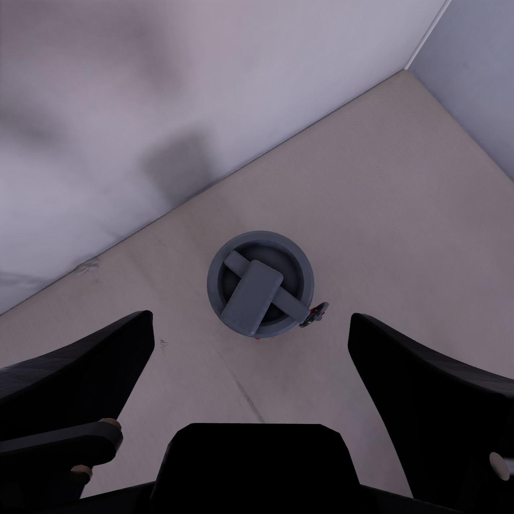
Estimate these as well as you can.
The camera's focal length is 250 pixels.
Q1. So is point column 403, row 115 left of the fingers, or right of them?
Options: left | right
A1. right

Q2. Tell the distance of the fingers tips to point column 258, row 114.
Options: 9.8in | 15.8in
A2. 9.8in

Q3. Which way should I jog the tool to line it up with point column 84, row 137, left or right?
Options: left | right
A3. left

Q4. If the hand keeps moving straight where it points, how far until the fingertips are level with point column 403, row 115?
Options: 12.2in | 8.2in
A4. 12.2in

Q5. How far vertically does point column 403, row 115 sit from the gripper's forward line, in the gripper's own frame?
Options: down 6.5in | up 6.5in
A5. up 6.5in

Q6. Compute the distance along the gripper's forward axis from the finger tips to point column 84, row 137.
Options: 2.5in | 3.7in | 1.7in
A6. 3.7in

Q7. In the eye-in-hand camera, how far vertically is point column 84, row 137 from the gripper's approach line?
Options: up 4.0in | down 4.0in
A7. up 4.0in

